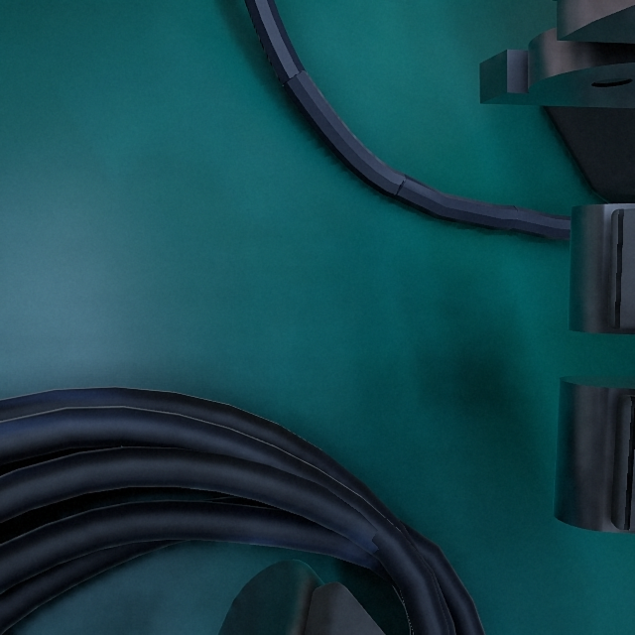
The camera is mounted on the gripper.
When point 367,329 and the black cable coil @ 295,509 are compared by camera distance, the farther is point 367,329.
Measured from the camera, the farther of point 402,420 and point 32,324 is point 402,420.
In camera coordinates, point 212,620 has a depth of 0.13 metres.
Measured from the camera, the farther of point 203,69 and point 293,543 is point 203,69.
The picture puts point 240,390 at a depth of 0.14 metres.
